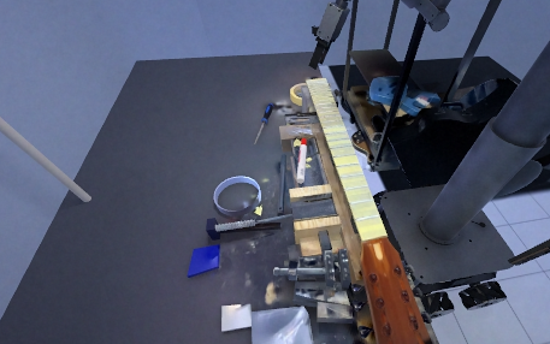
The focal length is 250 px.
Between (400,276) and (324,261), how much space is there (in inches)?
4.86

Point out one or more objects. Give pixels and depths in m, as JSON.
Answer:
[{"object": "metal screw clamp", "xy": [338, 273], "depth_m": 0.404}, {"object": "flat white square", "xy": [238, 318], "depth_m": 0.400}]

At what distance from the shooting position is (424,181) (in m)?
1.472

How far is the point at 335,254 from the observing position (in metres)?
0.419

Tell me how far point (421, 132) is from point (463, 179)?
49.3cm

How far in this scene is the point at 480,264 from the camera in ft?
2.918

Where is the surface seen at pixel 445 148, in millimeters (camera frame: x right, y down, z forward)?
(969, -133, 1276)

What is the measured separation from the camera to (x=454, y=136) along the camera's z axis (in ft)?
3.991

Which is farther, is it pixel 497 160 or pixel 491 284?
pixel 491 284

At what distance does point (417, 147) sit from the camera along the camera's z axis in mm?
1256

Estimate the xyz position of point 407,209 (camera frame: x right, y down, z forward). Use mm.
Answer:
(658, 188, 1119)

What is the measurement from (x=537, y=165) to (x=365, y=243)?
1739 millimetres

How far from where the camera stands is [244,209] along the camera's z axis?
53.8cm

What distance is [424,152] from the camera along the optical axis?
4.217 feet

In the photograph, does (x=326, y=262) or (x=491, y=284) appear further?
(x=491, y=284)

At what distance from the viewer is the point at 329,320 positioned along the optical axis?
1.203 feet

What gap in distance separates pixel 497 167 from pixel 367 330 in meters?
0.684

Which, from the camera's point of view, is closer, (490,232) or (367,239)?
(367,239)
